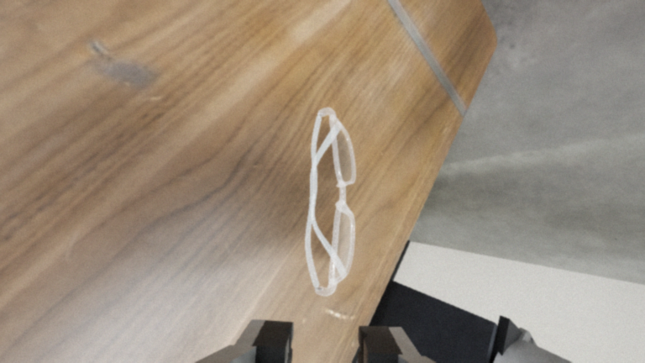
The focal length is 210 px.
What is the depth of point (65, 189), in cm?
11.3
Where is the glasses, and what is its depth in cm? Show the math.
Location: (343, 212)
Endpoints: (329, 294), (331, 109)
Apparent size = sqrt((331 - 329)^2 + (294 - 109)^2) = 185 px
Real size: about 13.2 cm
Depth = focal length * real size / apparent size = 210 * 13.2 / 185 = 15.0 cm
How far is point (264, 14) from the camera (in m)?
0.18
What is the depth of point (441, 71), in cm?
29.5
